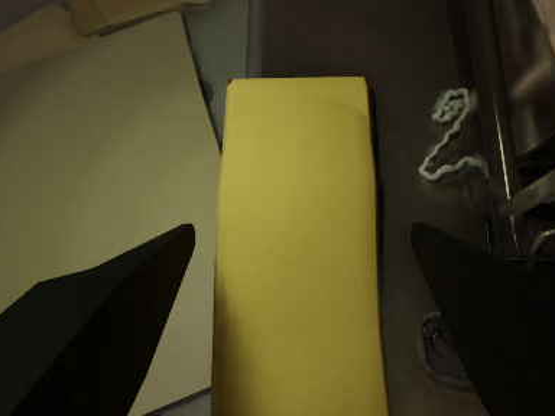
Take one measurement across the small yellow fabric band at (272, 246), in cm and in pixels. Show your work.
Actual span ~ 4.5 cm
Edge pixels: (215, 246), (378, 246)
Span in pixels = 378 - 215 = 163 px
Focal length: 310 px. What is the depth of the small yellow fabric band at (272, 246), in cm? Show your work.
Distance = focal length * actual span / span in pixels = 310 * 4.5 / 163 = 8.6 cm
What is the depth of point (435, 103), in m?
0.104
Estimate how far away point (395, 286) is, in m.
0.088
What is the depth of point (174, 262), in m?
0.067
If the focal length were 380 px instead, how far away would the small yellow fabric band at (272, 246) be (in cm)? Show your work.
Distance = focal length * actual span / span in pixels = 380 * 4.5 / 163 = 10.5 cm
